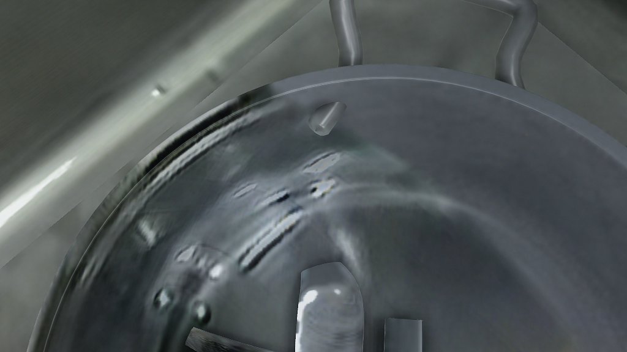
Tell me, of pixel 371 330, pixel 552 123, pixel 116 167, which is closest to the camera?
pixel 552 123

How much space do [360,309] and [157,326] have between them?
3.83 inches

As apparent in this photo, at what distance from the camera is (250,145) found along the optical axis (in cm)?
31.0

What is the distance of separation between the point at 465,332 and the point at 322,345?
0.071 m

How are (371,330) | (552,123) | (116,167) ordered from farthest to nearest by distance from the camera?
(116,167) → (371,330) → (552,123)

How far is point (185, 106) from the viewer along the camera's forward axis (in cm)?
37.6

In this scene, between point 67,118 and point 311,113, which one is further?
point 67,118

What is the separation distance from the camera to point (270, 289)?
1.144 ft

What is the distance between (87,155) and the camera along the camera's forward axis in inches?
14.35

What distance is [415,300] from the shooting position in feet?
1.126

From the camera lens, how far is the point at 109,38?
13.30 inches

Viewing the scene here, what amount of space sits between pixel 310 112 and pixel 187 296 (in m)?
0.113

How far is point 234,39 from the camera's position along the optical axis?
15.11 inches

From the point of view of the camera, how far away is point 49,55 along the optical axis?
0.318 metres

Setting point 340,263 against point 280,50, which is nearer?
point 340,263

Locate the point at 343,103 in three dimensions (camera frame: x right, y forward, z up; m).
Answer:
(0.013, 0.303, 0.031)

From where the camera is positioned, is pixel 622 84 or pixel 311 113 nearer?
pixel 311 113

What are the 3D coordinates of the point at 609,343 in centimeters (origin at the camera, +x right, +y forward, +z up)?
(13.7, 32.6, -7.8)

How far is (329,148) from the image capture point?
0.335 m

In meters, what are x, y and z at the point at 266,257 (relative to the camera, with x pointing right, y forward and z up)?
(-0.024, 0.354, -0.041)

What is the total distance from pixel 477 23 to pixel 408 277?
147 millimetres

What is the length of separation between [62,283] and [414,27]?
232 mm

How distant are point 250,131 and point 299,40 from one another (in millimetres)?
104
